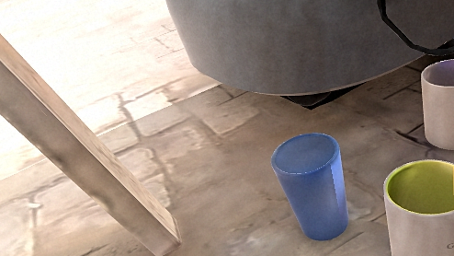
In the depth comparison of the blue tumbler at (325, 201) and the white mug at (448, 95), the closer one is the blue tumbler.
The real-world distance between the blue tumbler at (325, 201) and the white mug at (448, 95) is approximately 21.6 cm.
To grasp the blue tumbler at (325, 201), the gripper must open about 6.7 cm.
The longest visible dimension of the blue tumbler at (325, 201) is 12.3 cm.
